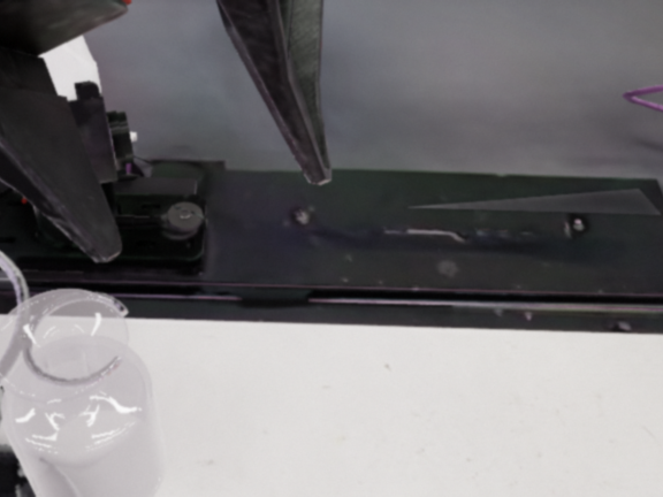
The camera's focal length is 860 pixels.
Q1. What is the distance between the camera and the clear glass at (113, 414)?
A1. 378 millimetres

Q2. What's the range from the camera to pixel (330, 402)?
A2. 627 millimetres

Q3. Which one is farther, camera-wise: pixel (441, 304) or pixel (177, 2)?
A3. pixel (177, 2)

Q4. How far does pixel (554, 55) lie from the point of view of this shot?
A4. 912 millimetres

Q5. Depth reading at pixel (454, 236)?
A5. 739 millimetres

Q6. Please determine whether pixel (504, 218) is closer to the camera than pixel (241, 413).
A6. no

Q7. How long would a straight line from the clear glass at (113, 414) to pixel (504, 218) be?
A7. 464 millimetres

